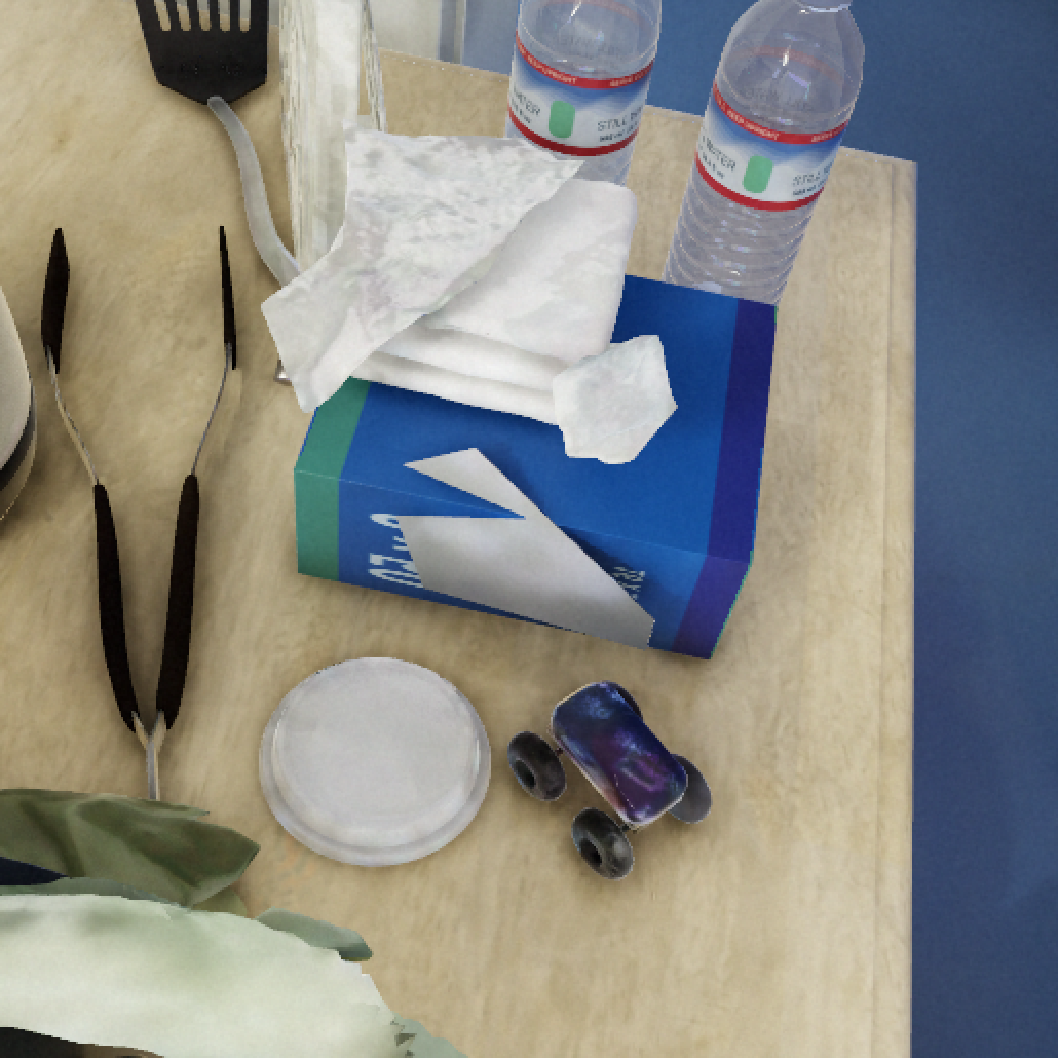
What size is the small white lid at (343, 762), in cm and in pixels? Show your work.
Actual span ≈ 9.2 cm
Edges: (258, 762), (490, 762)
Span in the image = 490 − 258 = 232 px
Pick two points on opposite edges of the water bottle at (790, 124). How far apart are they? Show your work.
Actual span ≈ 6.2 cm
Edges: (709, 100), (841, 140)
Span in the image = √((841 − 709)² + (140 − 100)²) = 138 px
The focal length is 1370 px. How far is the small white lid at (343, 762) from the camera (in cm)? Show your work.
Depth = focal length × actual span ÷ span in the image = 1370 × 9.2 ÷ 232 = 54.3 cm
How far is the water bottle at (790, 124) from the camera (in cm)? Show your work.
Depth = focal length × actual span ÷ span in the image = 1370 × 6.2 ÷ 138 = 61.6 cm
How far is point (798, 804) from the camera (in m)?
0.57
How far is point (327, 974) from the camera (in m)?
0.31
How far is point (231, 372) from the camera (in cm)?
64.5
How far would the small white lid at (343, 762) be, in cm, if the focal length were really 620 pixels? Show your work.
Depth = focal length × actual span ÷ span in the image = 620 × 9.2 ÷ 232 = 24.6 cm
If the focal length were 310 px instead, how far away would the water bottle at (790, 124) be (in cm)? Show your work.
Depth = focal length × actual span ÷ span in the image = 310 × 6.2 ÷ 138 = 13.9 cm
